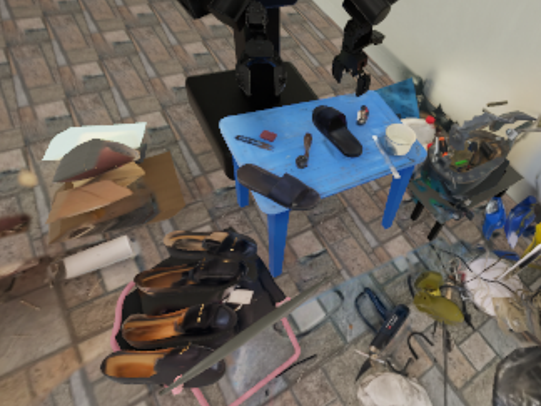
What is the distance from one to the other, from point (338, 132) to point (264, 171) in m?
0.334

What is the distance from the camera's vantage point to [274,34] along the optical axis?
158.7cm

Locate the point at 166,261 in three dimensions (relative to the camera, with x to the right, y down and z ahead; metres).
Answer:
(-0.315, 0.186, 1.291)

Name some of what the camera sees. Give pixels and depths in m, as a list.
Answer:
- folding chair [262,311]: 1.197 m
- black loafer [214,241]: 1.242 m
- black slide sandal [288,189]: 1.173 m

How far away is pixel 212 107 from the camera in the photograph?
1.852m

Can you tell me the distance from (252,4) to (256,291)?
87.4 cm

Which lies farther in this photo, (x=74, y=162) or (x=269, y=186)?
(x=74, y=162)

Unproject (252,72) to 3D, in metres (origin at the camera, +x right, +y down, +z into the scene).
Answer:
(-0.067, -0.564, 1.694)

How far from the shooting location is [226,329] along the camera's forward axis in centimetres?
114.8

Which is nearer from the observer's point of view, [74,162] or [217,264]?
[217,264]

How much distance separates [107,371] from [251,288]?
1.351 feet

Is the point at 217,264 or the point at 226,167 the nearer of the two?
the point at 217,264

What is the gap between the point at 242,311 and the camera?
3.938 ft

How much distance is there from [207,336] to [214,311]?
0.070 m

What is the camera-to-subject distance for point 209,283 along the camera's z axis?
1.185m

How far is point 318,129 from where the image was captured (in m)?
1.420

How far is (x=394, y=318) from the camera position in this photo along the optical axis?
1425 millimetres

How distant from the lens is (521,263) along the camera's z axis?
1.327 m
